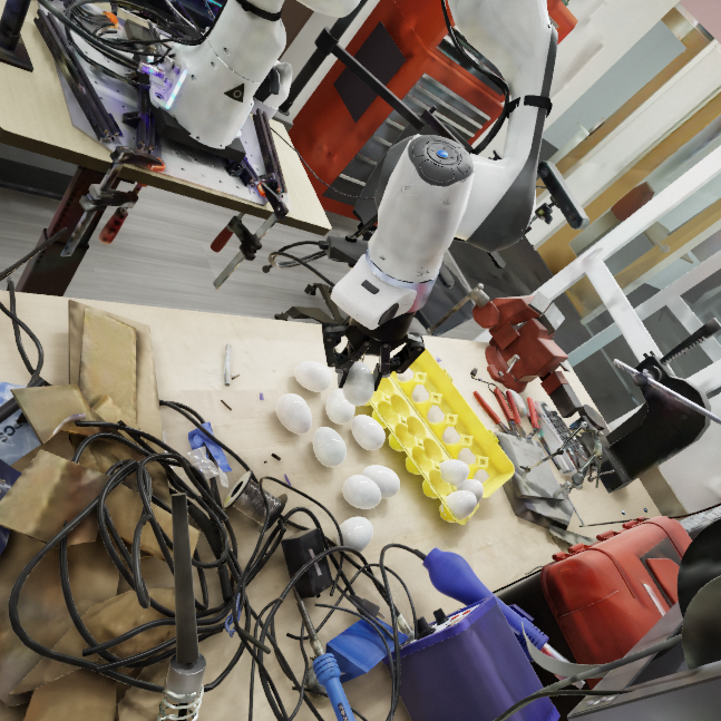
Length of the straight line joining the white egg at <362, 382> and the blue hot air gun handle at <458, 571>?
=> 28.4 centimetres
I'd like the distance from the camera to the yellow egg tray at <426, 434>.
=> 102.2 centimetres
How far is the blue hot air gun handle at <458, 571> from where the picture was taken?
=> 78.0 centimetres
Find the real distance, not the image one, between point <80, 107> and the yellow egg tray at <426, 434>.
=> 79.0 centimetres
So how far away from us is point <80, 107> in this picture?
=> 99.1 centimetres
Along the viewing direction, how far away is the white egg at <362, 382>?
=> 81.1 centimetres
Say how much deeper point <232, 190> sits than point <720, 666>.
=> 75.4 centimetres
How far is point <125, 585> from me, looking through this camera?
=> 58.2 centimetres
